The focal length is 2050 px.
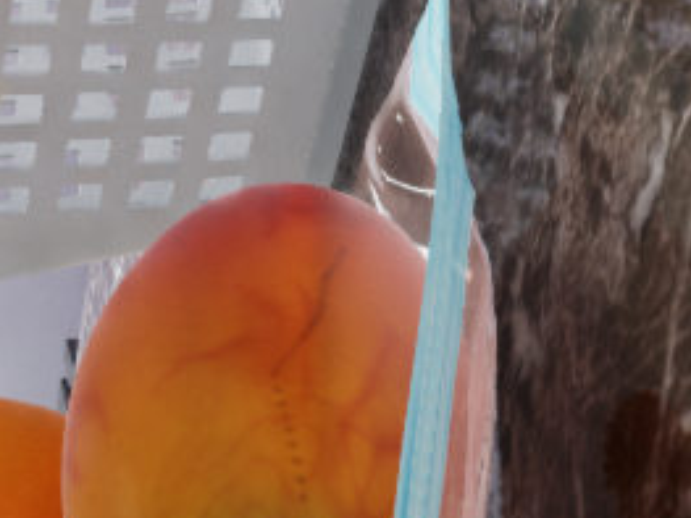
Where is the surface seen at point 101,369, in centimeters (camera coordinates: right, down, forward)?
(-2.8, 1.2, 23.5)

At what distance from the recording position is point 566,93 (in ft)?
0.875

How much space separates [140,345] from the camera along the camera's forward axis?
23.1 centimetres

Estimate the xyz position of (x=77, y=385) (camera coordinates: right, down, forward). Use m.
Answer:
(-0.031, 0.015, 0.242)

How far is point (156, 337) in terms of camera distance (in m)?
0.230

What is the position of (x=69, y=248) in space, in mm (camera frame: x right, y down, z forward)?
(-52, -2, 389)

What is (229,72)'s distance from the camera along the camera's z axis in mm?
374

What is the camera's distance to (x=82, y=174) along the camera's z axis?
0.377 meters

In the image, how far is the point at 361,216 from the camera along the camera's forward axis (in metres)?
0.263

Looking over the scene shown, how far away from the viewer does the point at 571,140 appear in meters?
0.263

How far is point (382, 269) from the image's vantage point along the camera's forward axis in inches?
9.76

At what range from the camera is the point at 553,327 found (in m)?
0.262
